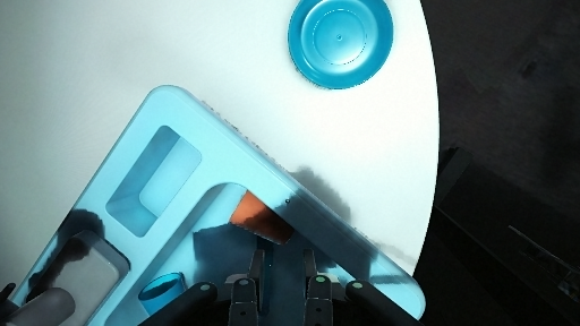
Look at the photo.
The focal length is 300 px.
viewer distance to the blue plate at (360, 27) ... 28.5cm
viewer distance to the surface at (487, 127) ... 126.7cm
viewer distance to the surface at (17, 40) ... 32.9cm
